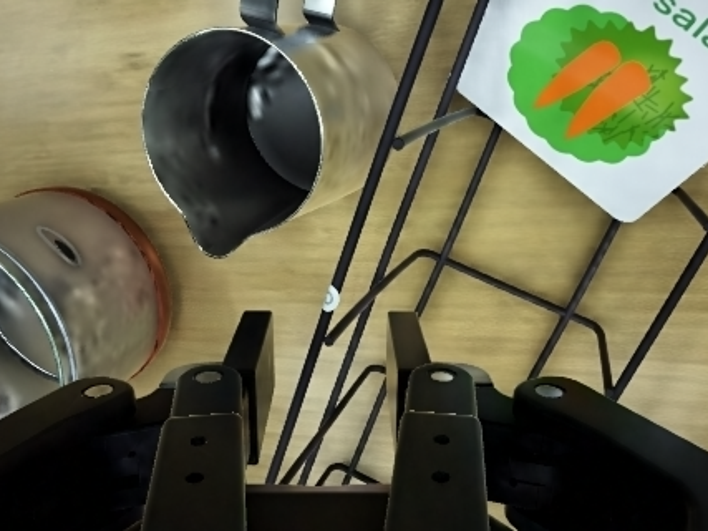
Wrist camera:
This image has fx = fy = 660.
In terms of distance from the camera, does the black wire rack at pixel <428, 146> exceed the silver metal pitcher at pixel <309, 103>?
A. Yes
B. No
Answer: B
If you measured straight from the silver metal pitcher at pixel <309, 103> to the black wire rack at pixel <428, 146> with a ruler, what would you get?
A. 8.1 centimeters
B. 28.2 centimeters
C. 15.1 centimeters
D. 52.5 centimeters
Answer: A
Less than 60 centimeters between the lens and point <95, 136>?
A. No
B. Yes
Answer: B
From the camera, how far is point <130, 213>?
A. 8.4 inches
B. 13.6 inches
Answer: B
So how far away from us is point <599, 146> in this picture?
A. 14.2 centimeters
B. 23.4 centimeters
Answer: B
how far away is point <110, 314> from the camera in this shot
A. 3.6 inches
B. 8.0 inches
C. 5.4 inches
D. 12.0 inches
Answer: D
